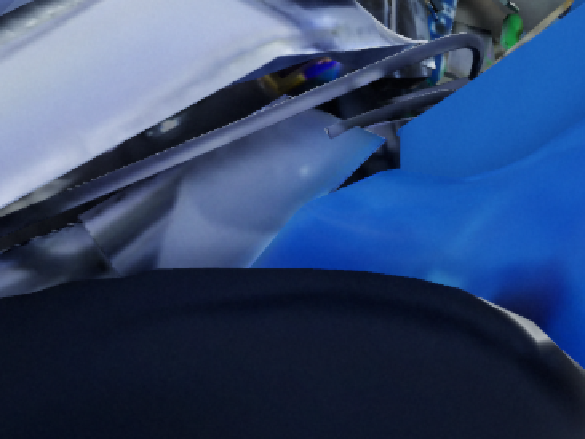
(1) What's the distance from my viewpoint to the point at (50, 13)? Use inches. Leave out the unit.
Solution: 2.7
(2) What's the distance from my viewpoint to the point at (104, 206)? Use inches. Leave out the unit.
Solution: 3.0
(3) What's the distance from my viewpoint to the point at (259, 179)? Use inches. Leave out the unit.
Solution: 3.2
(4) What's the distance from my viewpoint to the point at (473, 436)? Use inches. Leave out the unit.
Solution: 1.6
(5) What's the distance from my viewpoint to the point at (238, 125)? Use inches. Leave out the unit.
Solution: 3.0
